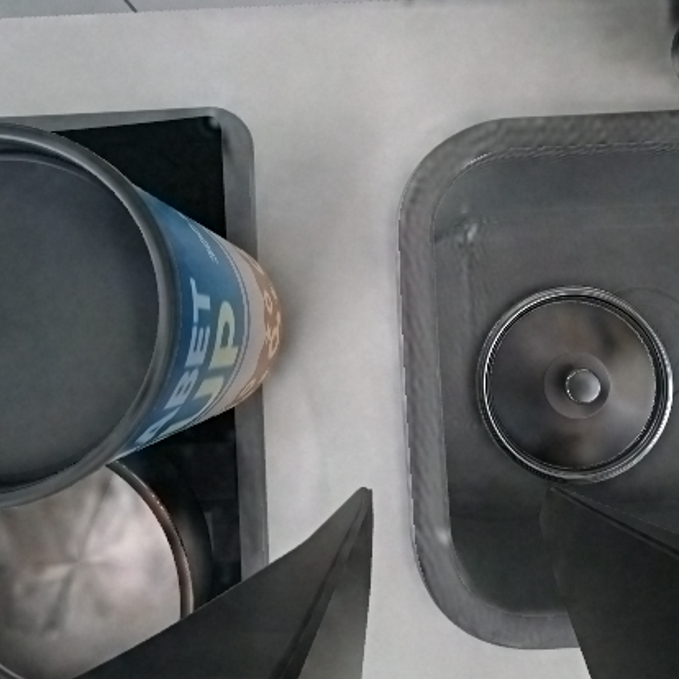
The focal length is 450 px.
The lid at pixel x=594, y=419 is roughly 9.6 centimeters across.
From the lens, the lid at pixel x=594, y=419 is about 21.6 centimeters away.
